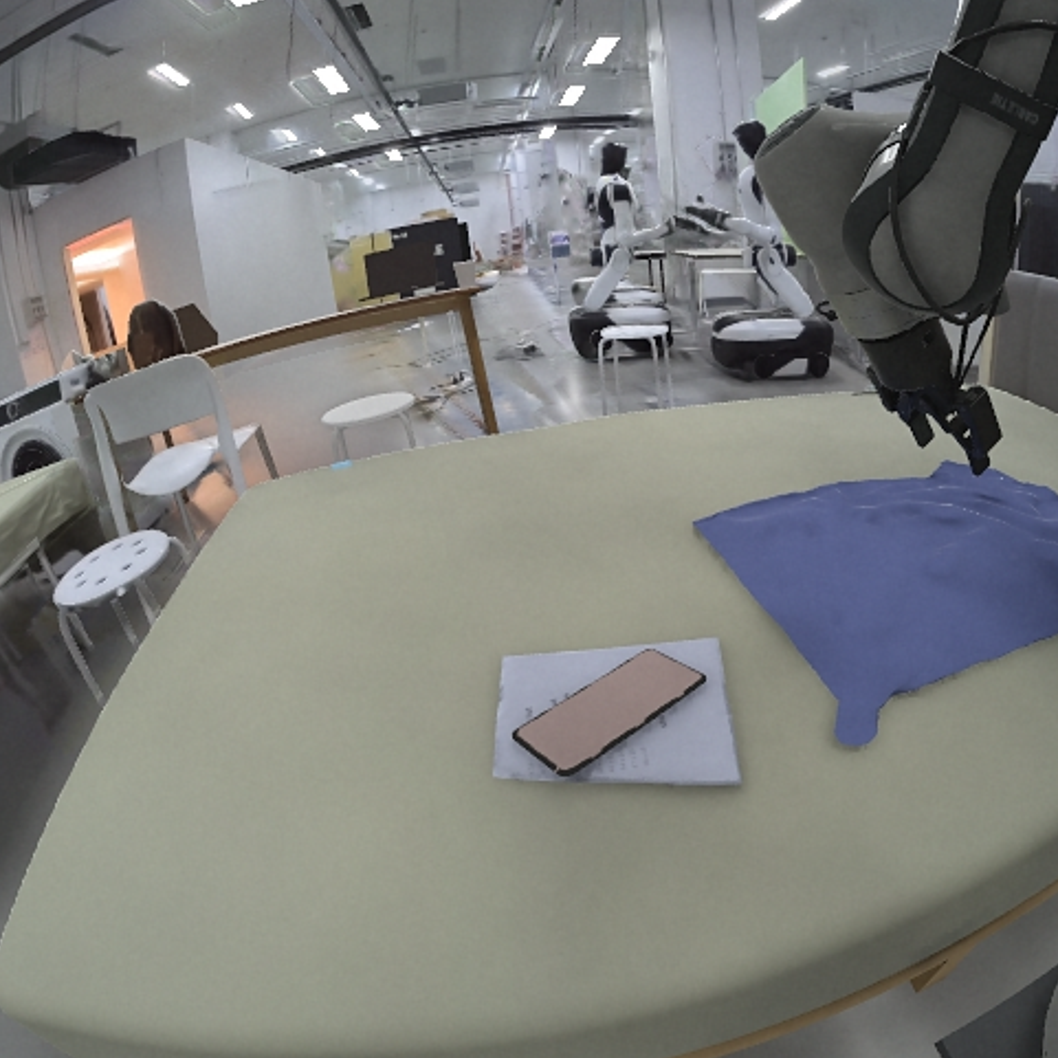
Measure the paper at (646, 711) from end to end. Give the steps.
True size ≈ 20.8 cm
Opposite edges: (497, 711), (730, 711)
Size in pixels = 730 - 497 = 233 px
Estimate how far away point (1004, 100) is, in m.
0.176
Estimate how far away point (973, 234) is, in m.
0.241
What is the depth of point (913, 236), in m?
0.258
